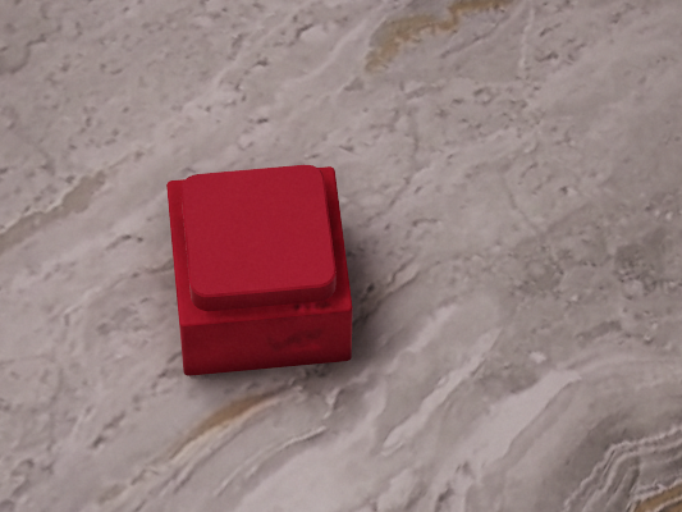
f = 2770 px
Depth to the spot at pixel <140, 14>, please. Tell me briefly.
The camera is 56.3 centimetres from the spot at pixel <140, 14>.
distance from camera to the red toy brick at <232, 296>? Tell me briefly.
Close to 50.1 centimetres.
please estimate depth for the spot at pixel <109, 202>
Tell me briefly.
Estimated at 54.0 centimetres.
